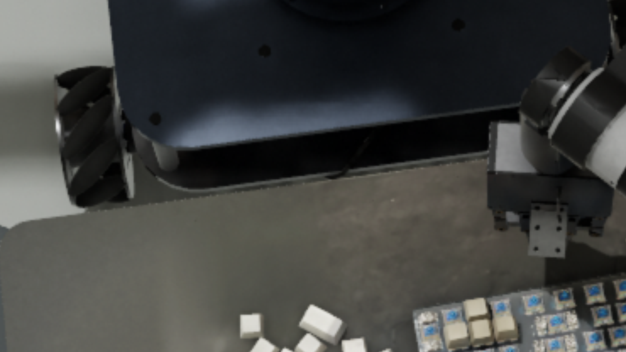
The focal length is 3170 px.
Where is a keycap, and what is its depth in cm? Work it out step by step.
Position in the image: (332, 325)
Edge pixels: (304, 315), (343, 334)
Size in pixels = √((343 - 304)² + (334 - 315)²) = 43 px
True size ≈ 3.4 cm
Depth = focal length · true size / size in pixels = 3170 · 3.4 / 43 = 250.7 cm
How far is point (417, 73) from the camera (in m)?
3.027
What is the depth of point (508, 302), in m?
2.482
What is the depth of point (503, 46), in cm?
303.3
